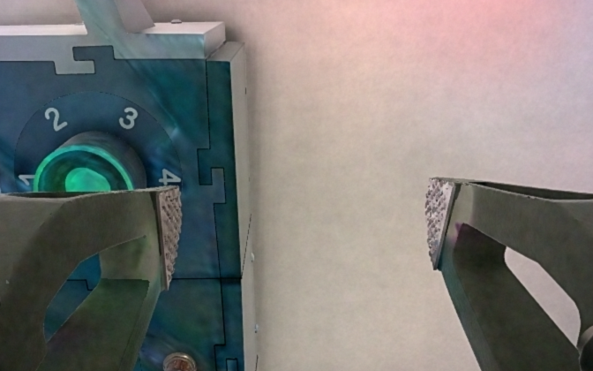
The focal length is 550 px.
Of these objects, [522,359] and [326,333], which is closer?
[522,359]

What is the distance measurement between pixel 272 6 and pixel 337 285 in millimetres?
174

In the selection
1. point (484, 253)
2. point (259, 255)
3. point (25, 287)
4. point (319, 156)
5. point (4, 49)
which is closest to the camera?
point (25, 287)

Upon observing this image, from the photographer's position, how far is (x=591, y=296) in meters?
0.078

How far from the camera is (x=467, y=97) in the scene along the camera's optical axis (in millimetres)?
314

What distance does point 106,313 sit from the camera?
0.118 meters

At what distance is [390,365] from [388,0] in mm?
235

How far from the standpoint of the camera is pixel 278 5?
0.296 metres

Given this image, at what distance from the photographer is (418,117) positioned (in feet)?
1.042

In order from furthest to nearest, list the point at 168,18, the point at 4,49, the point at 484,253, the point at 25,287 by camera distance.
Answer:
the point at 168,18 > the point at 4,49 > the point at 484,253 > the point at 25,287

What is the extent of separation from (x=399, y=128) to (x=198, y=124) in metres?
0.132

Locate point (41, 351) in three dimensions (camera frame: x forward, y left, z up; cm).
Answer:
(7.9, 3.7, -2.4)

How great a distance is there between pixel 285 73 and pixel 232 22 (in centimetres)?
3.9

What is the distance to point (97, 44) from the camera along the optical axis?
223 millimetres

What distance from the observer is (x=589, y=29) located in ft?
0.992

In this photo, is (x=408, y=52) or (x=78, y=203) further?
(x=408, y=52)

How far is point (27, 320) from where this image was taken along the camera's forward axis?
0.075 m

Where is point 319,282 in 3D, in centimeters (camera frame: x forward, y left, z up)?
(35.4, -1.5, -6.2)

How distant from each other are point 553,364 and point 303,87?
0.739 feet

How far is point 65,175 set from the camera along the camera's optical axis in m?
0.220

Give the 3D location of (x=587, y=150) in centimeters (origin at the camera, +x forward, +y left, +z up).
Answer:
(32.6, -16.9, 2.0)

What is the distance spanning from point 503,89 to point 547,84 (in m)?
0.024

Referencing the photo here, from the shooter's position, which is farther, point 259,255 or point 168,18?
point 259,255
